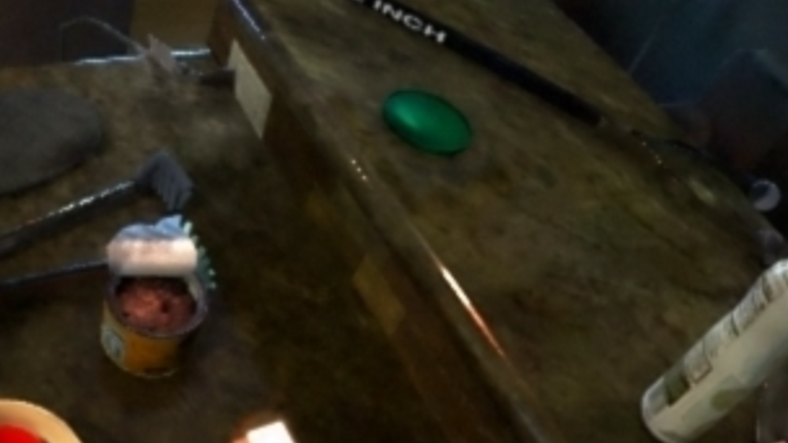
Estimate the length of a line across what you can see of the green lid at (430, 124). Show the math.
Real size ≈ 8.6 cm
Opposite edges: (384, 101), (468, 143)
Size in the image = √((468 − 384)² + (143 − 101)²) = 94 px
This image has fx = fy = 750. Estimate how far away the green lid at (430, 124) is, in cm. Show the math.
Distance from the camera = focal length × real size ÷ size in the image = 750 × 8.6 ÷ 94 = 68.6 cm
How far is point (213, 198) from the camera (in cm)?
76.0
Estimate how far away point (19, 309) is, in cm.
59.1
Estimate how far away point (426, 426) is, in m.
0.651
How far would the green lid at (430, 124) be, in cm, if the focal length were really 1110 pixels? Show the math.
Distance from the camera = focal length × real size ÷ size in the image = 1110 × 8.6 ÷ 94 = 101.6 cm
